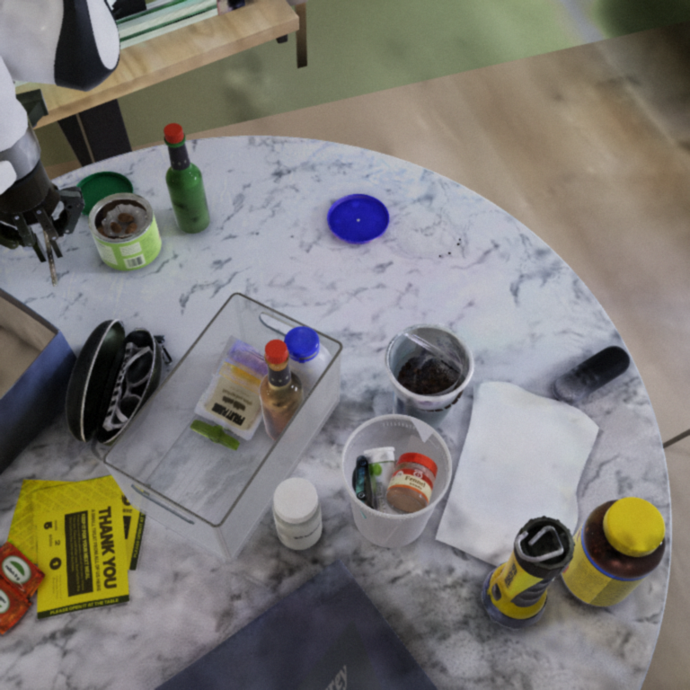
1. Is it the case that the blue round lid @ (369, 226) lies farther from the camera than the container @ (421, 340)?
Yes
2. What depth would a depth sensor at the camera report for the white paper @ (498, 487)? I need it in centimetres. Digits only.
101.4
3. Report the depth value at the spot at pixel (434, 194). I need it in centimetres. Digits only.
125.6
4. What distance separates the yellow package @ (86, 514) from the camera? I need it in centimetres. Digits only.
99.3
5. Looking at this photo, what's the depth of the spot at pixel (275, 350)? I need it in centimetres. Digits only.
89.6
